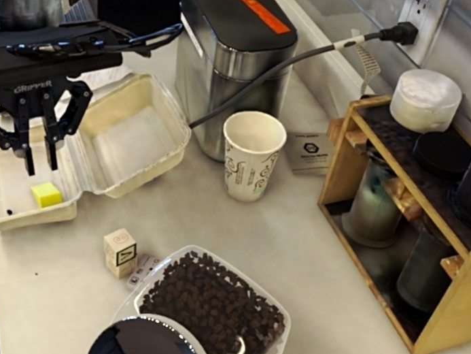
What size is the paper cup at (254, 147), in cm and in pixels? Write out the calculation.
Physical size ≈ 13.1 cm
Edges: (254, 111), (256, 199)
Size in pixels = √((256 − 254)² + (199 − 111)²) = 88 px
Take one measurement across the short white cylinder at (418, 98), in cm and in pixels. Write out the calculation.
Physical size ≈ 7.6 cm
Edges: (395, 90), (455, 112)
Size in pixels = √((455 − 395)² + (112 − 90)²) = 64 px
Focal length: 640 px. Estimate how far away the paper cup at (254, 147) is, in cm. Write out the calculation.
Depth = focal length × physical size ÷ size in pixels = 640 × 13.1 ÷ 88 = 95.3 cm
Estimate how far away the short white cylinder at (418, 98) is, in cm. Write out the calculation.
Depth = focal length × physical size ÷ size in pixels = 640 × 7.6 ÷ 64 = 76.0 cm
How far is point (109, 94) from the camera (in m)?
1.03
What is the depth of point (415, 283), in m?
0.79
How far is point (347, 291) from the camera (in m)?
0.86
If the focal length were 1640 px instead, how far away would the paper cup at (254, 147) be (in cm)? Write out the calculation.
Depth = focal length × physical size ÷ size in pixels = 1640 × 13.1 ÷ 88 = 244.1 cm
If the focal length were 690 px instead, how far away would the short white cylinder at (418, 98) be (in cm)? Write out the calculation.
Depth = focal length × physical size ÷ size in pixels = 690 × 7.6 ÷ 64 = 81.9 cm
